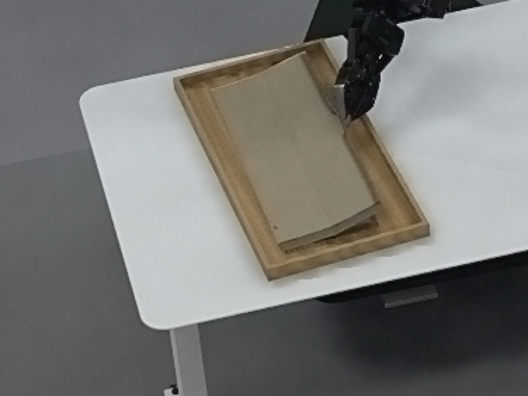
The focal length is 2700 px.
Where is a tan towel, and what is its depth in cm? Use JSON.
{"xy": [277, 101], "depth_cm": 434.8}
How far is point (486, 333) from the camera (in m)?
5.083
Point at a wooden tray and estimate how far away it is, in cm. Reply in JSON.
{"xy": [355, 249], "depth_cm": 408.6}
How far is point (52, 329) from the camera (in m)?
5.158
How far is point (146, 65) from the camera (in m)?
5.736
